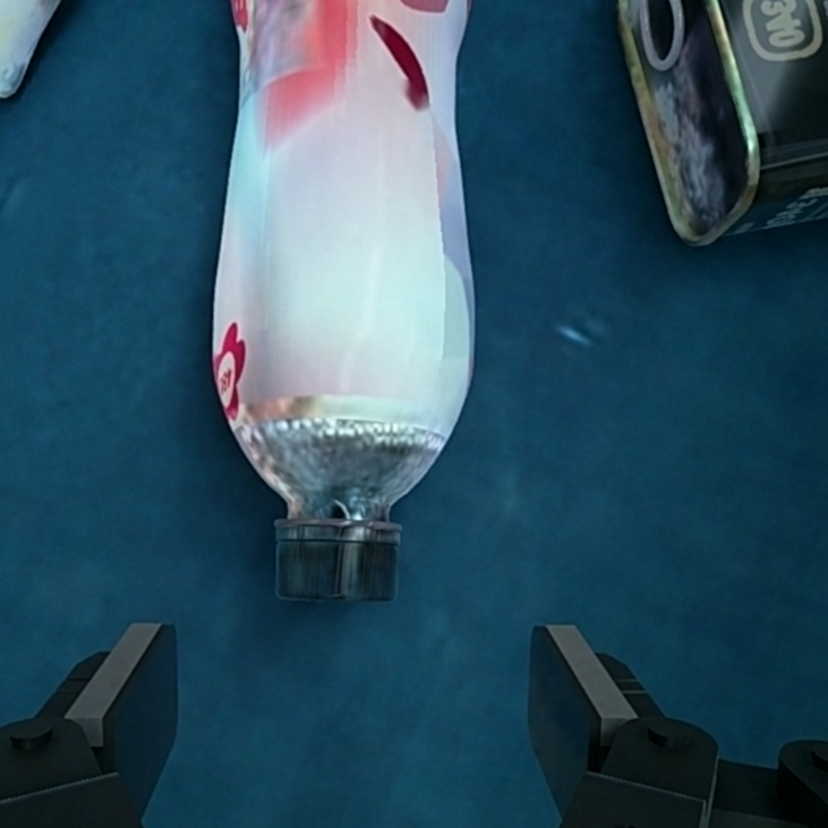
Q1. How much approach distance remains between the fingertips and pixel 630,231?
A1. 132 mm

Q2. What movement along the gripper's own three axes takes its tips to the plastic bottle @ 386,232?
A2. 8 mm right, 81 mm up, 60 mm forward

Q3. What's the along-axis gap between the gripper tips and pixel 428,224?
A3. 67 mm

